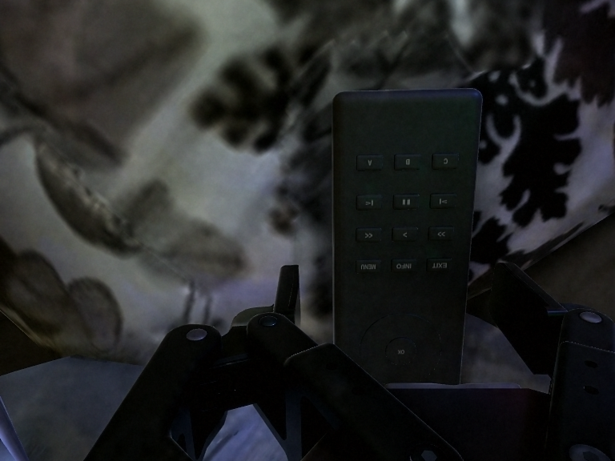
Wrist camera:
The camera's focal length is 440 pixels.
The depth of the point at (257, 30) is 5.7 inches.
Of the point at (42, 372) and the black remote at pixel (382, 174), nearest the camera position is the black remote at pixel (382, 174).
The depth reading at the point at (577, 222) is 7.3 inches.
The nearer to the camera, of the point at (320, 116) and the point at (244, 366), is the point at (244, 366).
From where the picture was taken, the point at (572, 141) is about 6.4 inches away.
